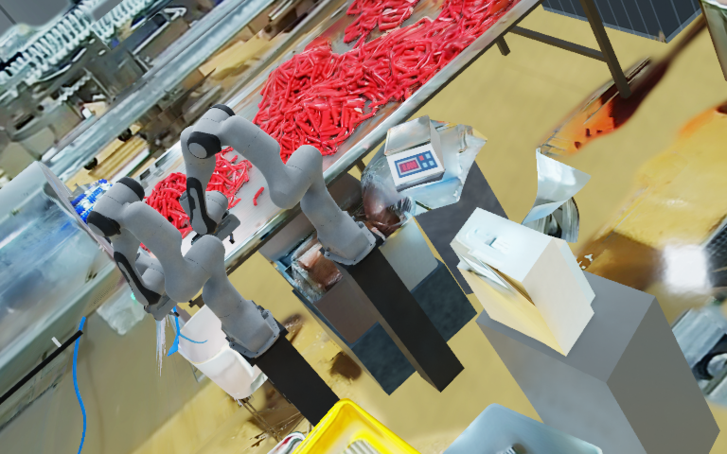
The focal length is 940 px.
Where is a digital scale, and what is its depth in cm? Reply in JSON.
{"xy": [413, 155], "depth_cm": 364.4}
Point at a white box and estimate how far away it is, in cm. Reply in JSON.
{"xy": [538, 266], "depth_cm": 254.1}
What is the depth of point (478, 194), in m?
3.818
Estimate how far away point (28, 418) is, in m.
3.734
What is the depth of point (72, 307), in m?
3.604
